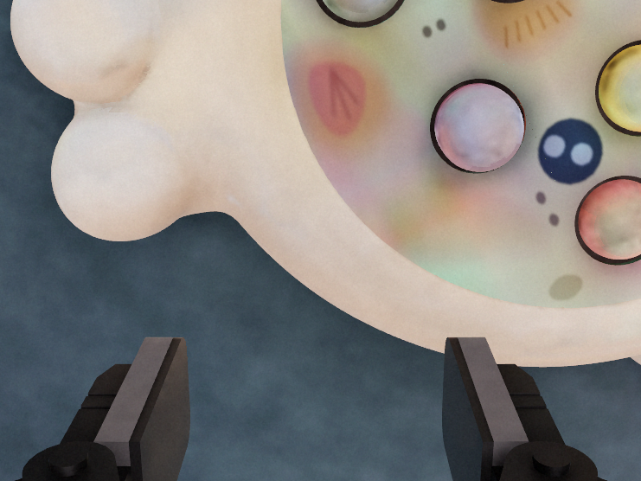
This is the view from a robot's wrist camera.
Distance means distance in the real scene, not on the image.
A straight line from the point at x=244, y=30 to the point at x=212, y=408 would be 13.5 cm long.
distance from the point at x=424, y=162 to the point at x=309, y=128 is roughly 3.0 cm
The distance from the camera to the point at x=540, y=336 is 22.8 cm.
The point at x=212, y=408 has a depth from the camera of 28.9 cm.
